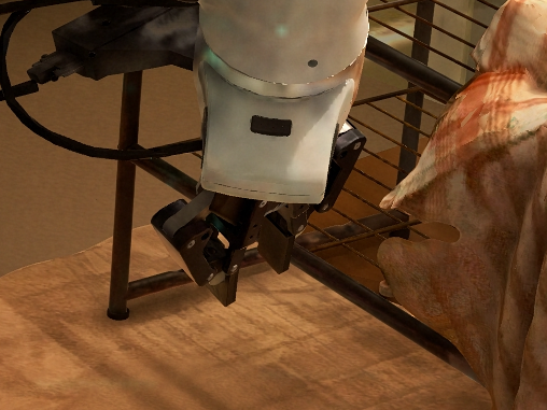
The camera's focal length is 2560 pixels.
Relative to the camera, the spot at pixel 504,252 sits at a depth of 1.56 metres.
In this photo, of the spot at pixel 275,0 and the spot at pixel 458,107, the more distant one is the spot at pixel 458,107.
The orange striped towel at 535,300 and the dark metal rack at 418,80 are 0.18 metres apart.
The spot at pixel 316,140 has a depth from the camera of 1.31 metres.
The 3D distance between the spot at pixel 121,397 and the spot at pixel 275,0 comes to 0.65 metres.
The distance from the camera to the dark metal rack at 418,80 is 1.62 metres.
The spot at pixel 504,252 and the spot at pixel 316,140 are 0.29 metres apart.
